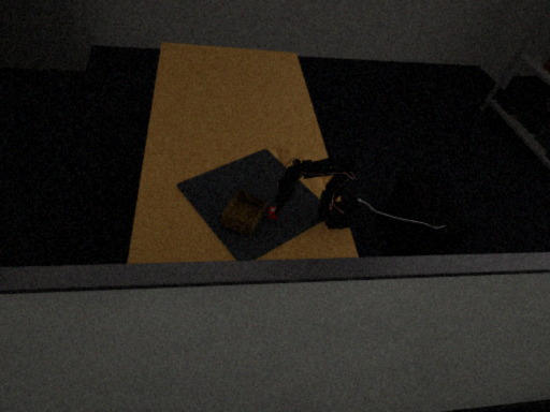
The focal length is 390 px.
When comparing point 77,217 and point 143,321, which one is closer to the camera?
point 143,321

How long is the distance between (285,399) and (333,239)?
51.1 centimetres

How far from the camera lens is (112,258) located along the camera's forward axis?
1.948 meters

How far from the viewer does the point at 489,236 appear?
7.998ft

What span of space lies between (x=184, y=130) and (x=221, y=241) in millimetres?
560

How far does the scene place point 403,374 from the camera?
1.142 meters

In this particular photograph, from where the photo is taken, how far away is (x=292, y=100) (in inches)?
70.25

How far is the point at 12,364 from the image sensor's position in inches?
29.27

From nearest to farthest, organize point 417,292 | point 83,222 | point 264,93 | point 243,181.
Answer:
1. point 417,292
2. point 243,181
3. point 264,93
4. point 83,222

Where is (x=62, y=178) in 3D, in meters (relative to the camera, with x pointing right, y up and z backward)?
(-1.221, 0.158, -2.243)

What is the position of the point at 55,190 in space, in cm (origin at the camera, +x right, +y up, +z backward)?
(-122.8, 8.7, -217.8)

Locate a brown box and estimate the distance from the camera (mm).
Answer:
[244,205], 1310 mm

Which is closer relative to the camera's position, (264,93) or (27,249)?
(264,93)

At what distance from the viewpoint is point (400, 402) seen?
1407mm

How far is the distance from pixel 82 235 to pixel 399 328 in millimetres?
1715

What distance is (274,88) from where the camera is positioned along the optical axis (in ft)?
5.998

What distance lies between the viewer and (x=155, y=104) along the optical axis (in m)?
1.612

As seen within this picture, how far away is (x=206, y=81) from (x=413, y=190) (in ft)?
3.813
